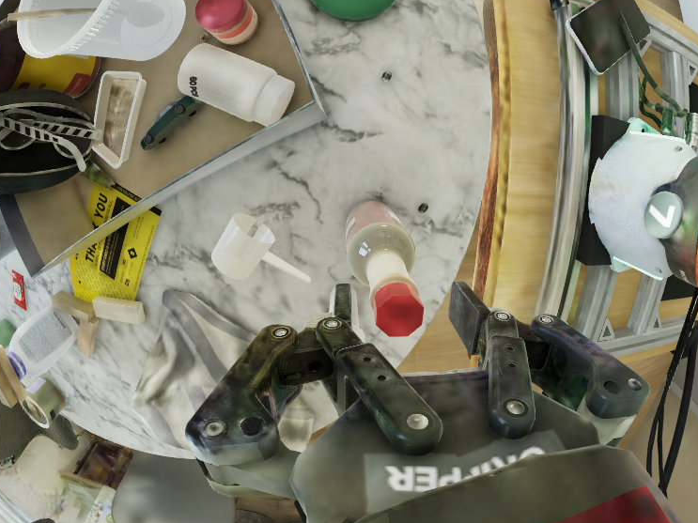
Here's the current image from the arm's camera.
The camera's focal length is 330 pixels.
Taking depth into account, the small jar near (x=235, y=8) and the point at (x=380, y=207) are 21 centimetres apart.
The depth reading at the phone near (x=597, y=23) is 22 centimetres.
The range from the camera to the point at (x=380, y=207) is 28 centimetres.
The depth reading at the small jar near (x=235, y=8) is 20 centimetres.
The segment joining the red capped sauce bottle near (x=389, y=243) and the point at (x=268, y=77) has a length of 16 centimetres.
